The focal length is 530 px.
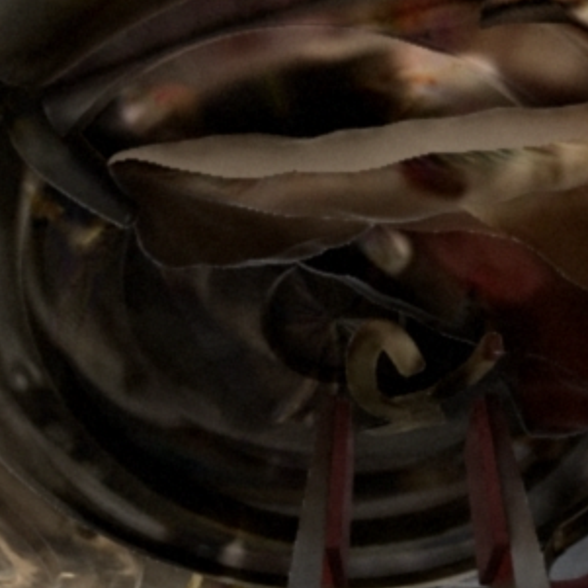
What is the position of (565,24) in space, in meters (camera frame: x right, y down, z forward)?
(0.049, -0.051, 0.080)

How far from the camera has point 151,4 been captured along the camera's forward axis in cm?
7.2

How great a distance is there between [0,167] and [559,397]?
147 millimetres

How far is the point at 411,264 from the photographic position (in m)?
0.11

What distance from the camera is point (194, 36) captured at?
0.299 feet

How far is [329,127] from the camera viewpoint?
0.411 ft

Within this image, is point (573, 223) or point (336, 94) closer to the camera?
point (573, 223)

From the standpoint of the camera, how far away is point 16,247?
0.391 feet

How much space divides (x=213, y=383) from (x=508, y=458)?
3.75 inches

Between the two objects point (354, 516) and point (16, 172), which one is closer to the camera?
point (16, 172)

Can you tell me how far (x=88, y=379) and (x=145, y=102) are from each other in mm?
85

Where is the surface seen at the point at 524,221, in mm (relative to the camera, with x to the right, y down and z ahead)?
(40, -13, 86)

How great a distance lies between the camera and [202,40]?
0.302 feet

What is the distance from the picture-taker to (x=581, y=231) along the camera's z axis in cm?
8.6

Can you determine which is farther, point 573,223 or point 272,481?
point 272,481

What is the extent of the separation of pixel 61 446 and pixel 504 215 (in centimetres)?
14.3

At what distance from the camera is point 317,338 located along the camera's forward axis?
168 mm

